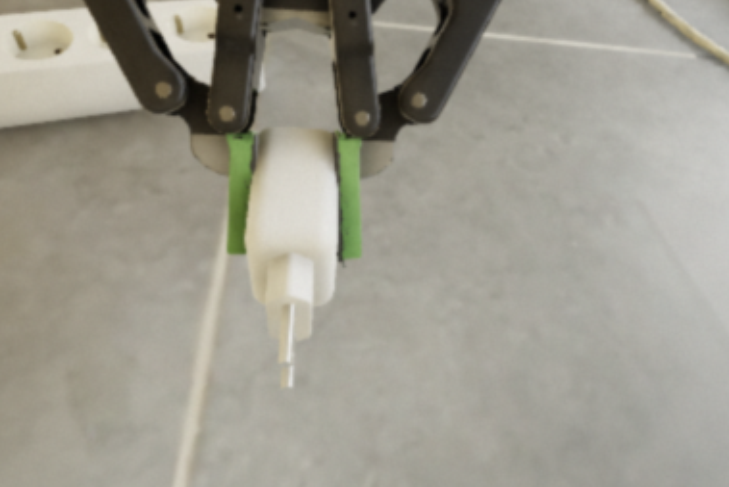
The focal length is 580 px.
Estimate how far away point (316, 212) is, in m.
0.171
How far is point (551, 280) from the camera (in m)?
0.316
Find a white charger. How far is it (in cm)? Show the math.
Position in the image: (299, 214)
Opposite edges: (291, 127), (291, 390)
Size in pixels = 390 − 127 = 263 px
True size ≈ 8.2 cm
Depth = focal length × true size ÷ size in pixels = 580 × 8.2 ÷ 263 = 18.1 cm
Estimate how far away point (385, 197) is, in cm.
33.5
